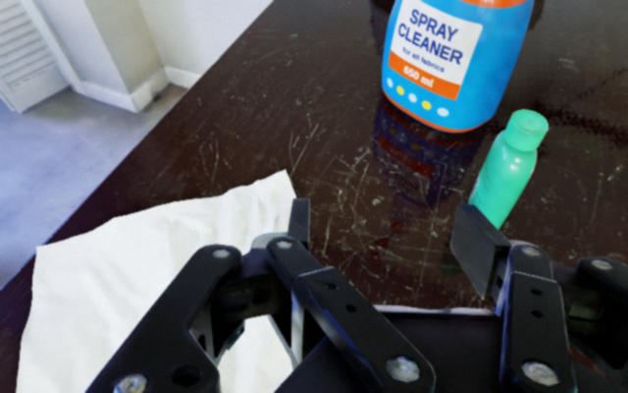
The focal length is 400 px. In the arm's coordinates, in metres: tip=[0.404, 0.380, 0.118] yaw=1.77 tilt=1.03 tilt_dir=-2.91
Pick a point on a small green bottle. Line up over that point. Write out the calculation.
Small green bottle: pixel (505, 187)
Spot straight below the gripper: (360, 314)
Offset right in the picture ~ 0.094 m
Offset up in the picture ~ 0.065 m
Picture right, in the arm's axes = (cos(yaw), sin(yaw)) = (cos(1.77), sin(1.77)) = (-0.198, 0.980)
Picture up, in the arm's axes = (-sin(yaw), cos(yaw)) = (-0.980, -0.198)
Move = offset right * picture right + offset up * picture up = 0.094 * (-0.198, 0.980) + 0.065 * (-0.980, -0.198) = (-0.082, 0.079) m
Goal = tip + move = (0.404, 0.380) + (-0.082, 0.079) = (0.322, 0.459) m
Distance to move = sqrt((-0.082)**2 + 0.079**2) = 0.114 m
Lined up before the move (within 0.02 m)? 0.114 >= 0.02, so no
